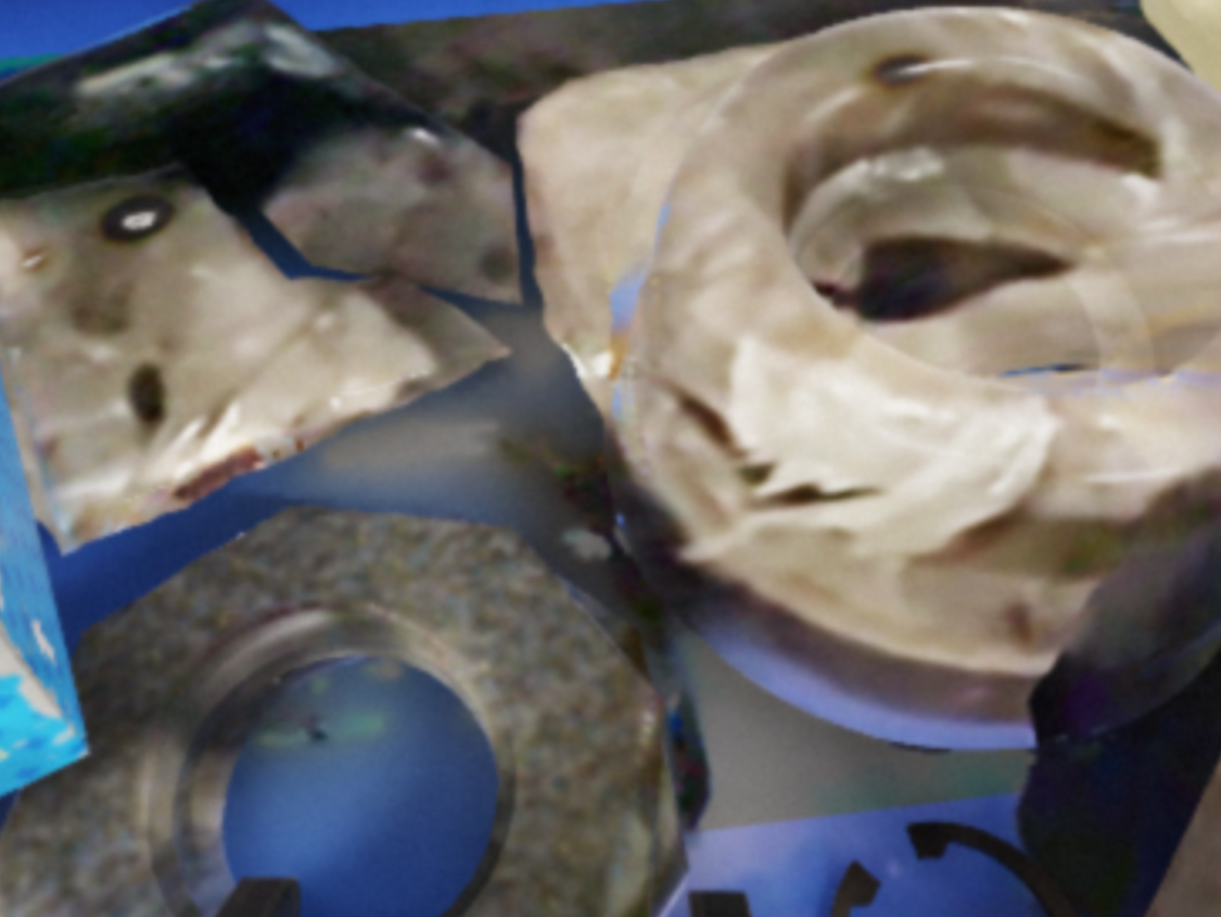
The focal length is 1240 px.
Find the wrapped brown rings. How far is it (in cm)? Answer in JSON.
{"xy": [1054, 372], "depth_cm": 27.1}
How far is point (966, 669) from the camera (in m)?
0.219
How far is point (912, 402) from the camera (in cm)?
19.8
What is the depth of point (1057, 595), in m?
0.204
